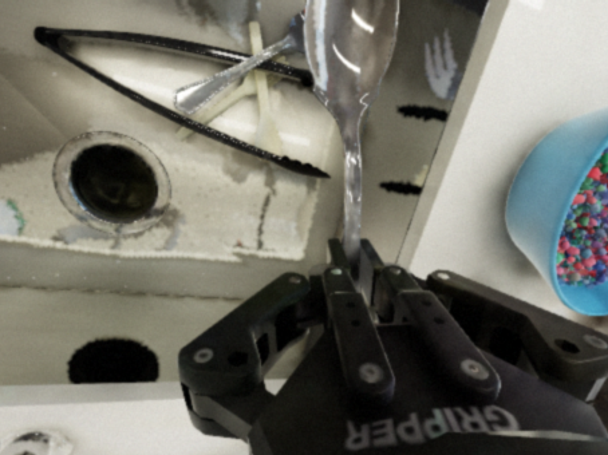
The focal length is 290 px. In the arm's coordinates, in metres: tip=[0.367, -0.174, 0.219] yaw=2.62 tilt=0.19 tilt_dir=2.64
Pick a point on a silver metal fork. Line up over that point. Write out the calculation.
Silver metal fork: at (188, 97)
Where the gripper would land: (282, 181)
Offset right in the image ≈ -0.095 m
Offset up in the image ≈ 0.094 m
Image right, in the arm's axes = (cos(yaw), sin(yaw)) = (cos(2.62), sin(2.62)) = (-0.867, 0.498)
Image up, in the arm's axes = (-sin(yaw), cos(yaw)) = (-0.498, -0.867)
Move = offset right × image right + offset up × image up = -0.095 × (-0.867, 0.498) + 0.094 × (-0.498, -0.867) = (0.036, -0.129) m
Goal = tip + move = (0.367, -0.174) + (0.036, -0.129) = (0.403, -0.303) m
Length of the move = √(0.036² + (-0.129)²) = 0.134 m
Lined up before moving (within 0.02 m)? 0.134 ≥ 0.02, so no
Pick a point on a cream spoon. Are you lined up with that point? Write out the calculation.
Cream spoon: at (272, 143)
Where the gripper would land: (282, 181)
Offset right in the image ≈ -0.010 m
Offset up in the image ≈ 0.046 m
Image right, in the arm's axes = (cos(yaw), sin(yaw)) = (cos(2.62), sin(2.62)) = (-0.867, 0.498)
Image up, in the arm's axes = (-sin(yaw), cos(yaw)) = (-0.498, -0.867)
Move = offset right × image right + offset up × image up = -0.010 × (-0.867, 0.498) + 0.046 × (-0.498, -0.867) = (-0.014, -0.045) m
Goal = tip + move = (0.367, -0.174) + (-0.014, -0.045) = (0.353, -0.219) m
Length of the move = √((-0.014)² + (-0.045)²) = 0.047 m
Lined up (within 0.02 m)? 0.047 ≥ 0.02, so no
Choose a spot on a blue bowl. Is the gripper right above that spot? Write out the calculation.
Blue bowl: at (528, 212)
Where the gripper would land: (282, 181)
Offset right in the image ≈ 0.151 m
Offset up in the image ≈ 0.007 m (measured in the arm's xy plane; from this camera angle, the point appears below the landing spot)
Image right, in the arm's axes = (cos(yaw), sin(yaw)) = (cos(2.62), sin(2.62)) = (-0.867, 0.498)
Image up, in the arm's axes = (-sin(yaw), cos(yaw)) = (-0.498, -0.867)
Move = offset right × image right + offset up × image up = 0.151 × (-0.867, 0.498) + 0.007 × (-0.498, -0.867) = (-0.134, 0.069) m
Goal = tip + move = (0.367, -0.174) + (-0.134, 0.069) = (0.233, -0.105) m
Length of the move = √((-0.134)² + 0.069²) = 0.151 m
Lined up (within 0.02 m)? 0.151 ≥ 0.02, so no
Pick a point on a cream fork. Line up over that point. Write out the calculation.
Cream fork: at (216, 111)
Where the gripper would land: (282, 181)
Offset right in the image ≈ -0.071 m
Offset up in the image ≈ 0.081 m
Image right, in the arm's axes = (cos(yaw), sin(yaw)) = (cos(2.62), sin(2.62)) = (-0.867, 0.498)
Image up, in the arm's axes = (-sin(yaw), cos(yaw)) = (-0.498, -0.867)
Move = offset right × image right + offset up × image up = -0.071 × (-0.867, 0.498) + 0.081 × (-0.498, -0.867) = (0.021, -0.106) m
Goal = tip + move = (0.367, -0.174) + (0.021, -0.106) = (0.388, -0.280) m
Length of the move = √(0.021² + (-0.106)²) = 0.108 m
Lined up before moving (within 0.02 m)? 0.108 ≥ 0.02, so no
